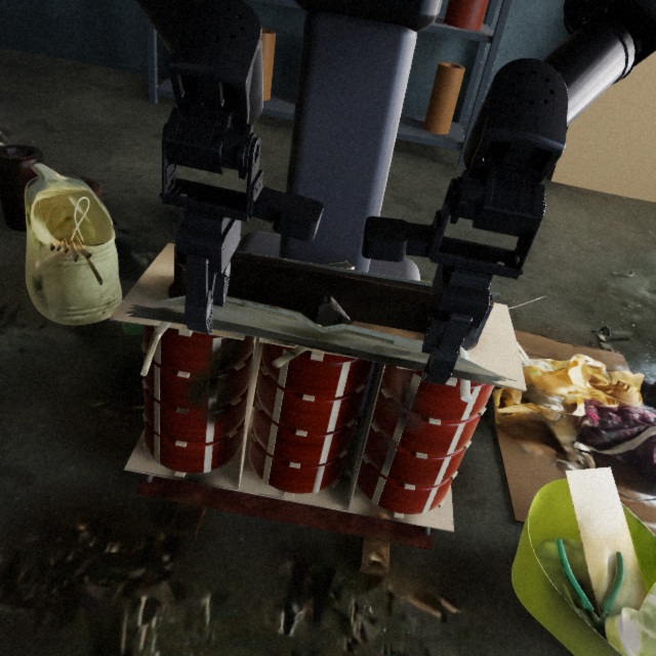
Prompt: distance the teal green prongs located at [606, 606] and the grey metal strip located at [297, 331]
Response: About 28.9 in.

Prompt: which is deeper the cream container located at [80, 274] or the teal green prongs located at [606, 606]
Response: The cream container.

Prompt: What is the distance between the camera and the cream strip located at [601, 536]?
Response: About 42.7 in.

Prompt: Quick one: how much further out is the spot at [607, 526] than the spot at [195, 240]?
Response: About 17.2 in.

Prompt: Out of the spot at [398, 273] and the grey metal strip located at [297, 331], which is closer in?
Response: The grey metal strip located at [297, 331].

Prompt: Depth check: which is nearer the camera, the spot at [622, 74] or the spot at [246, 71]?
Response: The spot at [246, 71].

